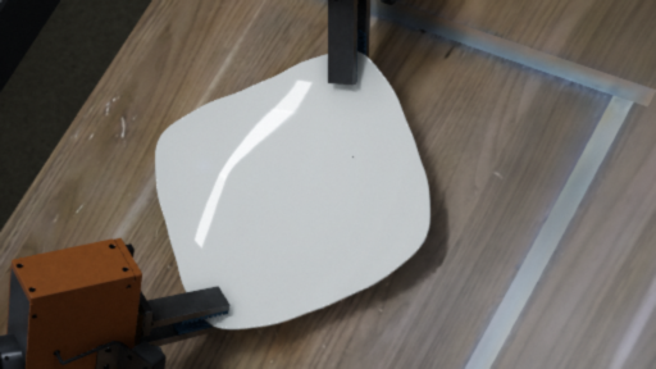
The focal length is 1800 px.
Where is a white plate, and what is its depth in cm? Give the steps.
Pixel: (264, 228)
Edges: (170, 241), (416, 143)
Apparent span = sqrt((416 - 170)^2 + (241 - 143)^2) = 265 px
True span: about 21.7 cm
Distance from the camera = focal length * true span / apparent span = 1800 * 21.7 / 265 = 147.4 cm
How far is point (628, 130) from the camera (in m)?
1.41
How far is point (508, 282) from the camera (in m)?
1.38
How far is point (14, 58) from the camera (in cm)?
284.4
